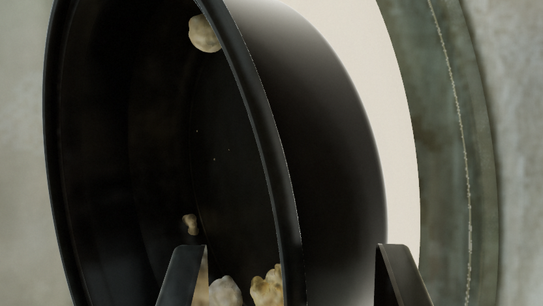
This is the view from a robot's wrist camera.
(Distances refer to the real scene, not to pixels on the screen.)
the point at 471,82 to the point at 316,38 straight line = 0.055 metres
how much farther the point at 42,8 is than the point at 446,304 = 0.213 metres
depth at the point at 433,46 = 0.188 metres
depth of the point at 316,38 = 0.217 metres
camera range to the point at 321,53 = 0.212 metres
